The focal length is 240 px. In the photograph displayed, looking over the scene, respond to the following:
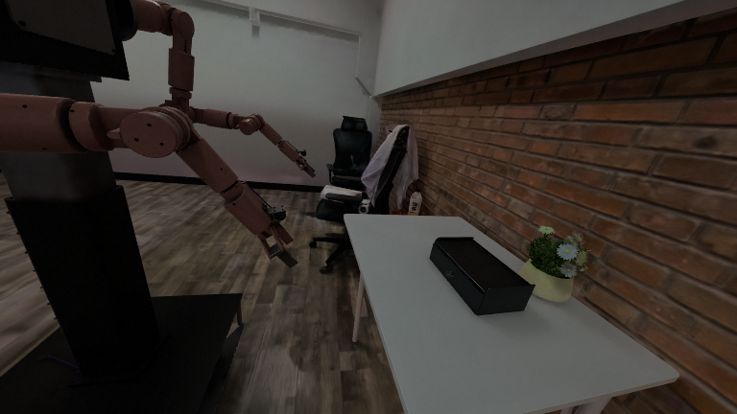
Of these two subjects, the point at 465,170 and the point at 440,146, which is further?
the point at 440,146

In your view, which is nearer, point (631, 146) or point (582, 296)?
point (631, 146)

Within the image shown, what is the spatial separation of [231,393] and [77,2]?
1326mm

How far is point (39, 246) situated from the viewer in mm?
549

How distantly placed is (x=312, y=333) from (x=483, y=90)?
1571 mm

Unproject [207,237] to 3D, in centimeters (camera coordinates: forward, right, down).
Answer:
(210.5, -143.4, 27.0)

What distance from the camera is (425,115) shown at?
181.7 cm

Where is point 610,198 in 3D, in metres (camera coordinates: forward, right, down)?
(0.630, 0.647, -0.022)

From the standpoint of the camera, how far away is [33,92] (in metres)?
0.457

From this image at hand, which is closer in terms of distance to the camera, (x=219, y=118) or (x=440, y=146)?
(x=219, y=118)

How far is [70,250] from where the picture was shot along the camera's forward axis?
566 mm

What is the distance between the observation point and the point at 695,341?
0.478m

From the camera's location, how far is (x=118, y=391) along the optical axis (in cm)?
69.1

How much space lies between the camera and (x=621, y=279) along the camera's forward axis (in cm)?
59.8

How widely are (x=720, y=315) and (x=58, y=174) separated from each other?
1.377 metres

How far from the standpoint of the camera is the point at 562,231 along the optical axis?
29.40 inches

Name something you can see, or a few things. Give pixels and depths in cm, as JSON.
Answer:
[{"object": "black box", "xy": [499, 286], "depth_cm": 57.5}, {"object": "artificial plant", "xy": [545, 264], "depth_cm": 61.7}, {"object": "chair", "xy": [391, 155], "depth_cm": 203.8}]

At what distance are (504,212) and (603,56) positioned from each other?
560 mm
